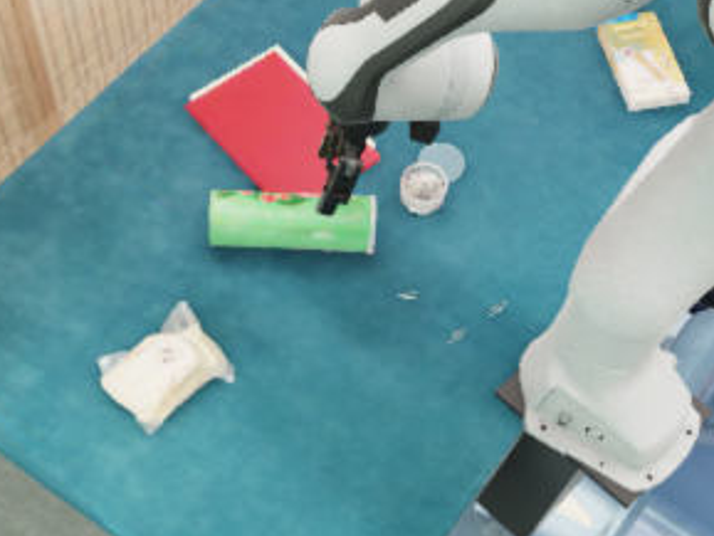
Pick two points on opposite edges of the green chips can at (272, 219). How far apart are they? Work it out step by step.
Physical size ≈ 19.1 cm
Edges: (210, 217), (370, 223)
Size in pixels = √((370 - 210)² + (223 - 217)²) = 160 px
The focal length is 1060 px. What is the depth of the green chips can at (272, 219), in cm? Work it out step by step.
Distance from the camera = focal length × physical size / size in pixels = 1060 × 19.1 / 160 = 126.5 cm
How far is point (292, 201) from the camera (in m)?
1.279
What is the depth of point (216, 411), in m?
1.226
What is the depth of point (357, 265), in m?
1.326
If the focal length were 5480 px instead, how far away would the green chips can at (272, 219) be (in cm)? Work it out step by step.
Distance from the camera = focal length × physical size / size in pixels = 5480 × 19.1 / 160 = 654.2 cm
